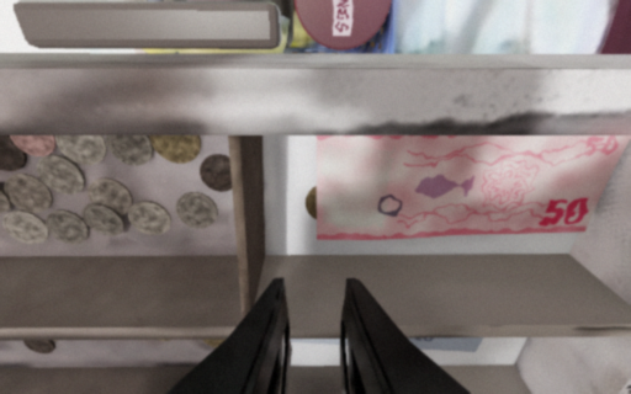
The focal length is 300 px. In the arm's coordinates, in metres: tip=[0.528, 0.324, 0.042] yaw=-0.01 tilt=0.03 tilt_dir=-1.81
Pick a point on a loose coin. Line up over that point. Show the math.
Loose coin: pixel (58, 174)
Going straight down, the gripper lands at: (313, 183)
Gap right in the picture: about -0.136 m
Gap up in the picture: about 0.005 m
Picture right, in the arm's axes = (cos(yaw), sin(yaw)) = (cos(-0.01), sin(-0.01)) = (1.000, -0.010)
Picture up, in the arm's axes = (-sin(yaw), cos(yaw)) = (0.010, 1.000)
Move = gap right * picture right + gap up * picture up = -0.136 * (1.000, -0.010) + 0.005 * (0.010, 1.000) = (-0.136, 0.006) m
Goal = tip + move = (0.528, 0.324) + (-0.136, 0.006) = (0.392, 0.330) m
Length of the move = sqrt((-0.136)^2 + 0.006^2) = 0.136 m
Lined up before the move (within 0.02 m)? 0.136 >= 0.02, so no
